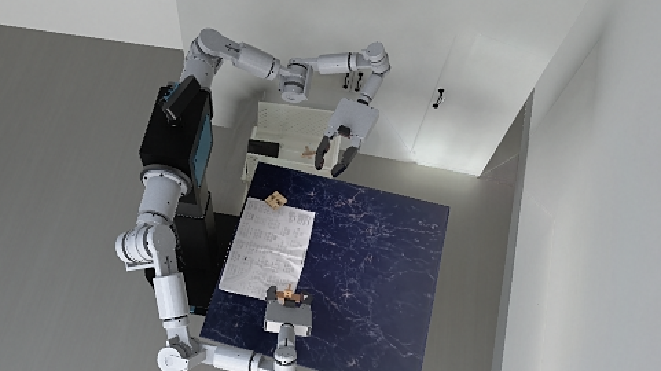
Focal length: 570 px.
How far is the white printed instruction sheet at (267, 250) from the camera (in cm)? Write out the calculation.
True size ≈ 29.0 cm
Edges: (233, 242), (304, 260)
Size in pixels = √((304 − 233)² + (260 − 242)²) = 73 px
Depth = focal length × true size / size in pixels = 570 × 29.0 / 73 = 226.4 cm
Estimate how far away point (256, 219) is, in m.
2.34
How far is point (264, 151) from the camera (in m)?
2.83
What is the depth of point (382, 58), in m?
2.07
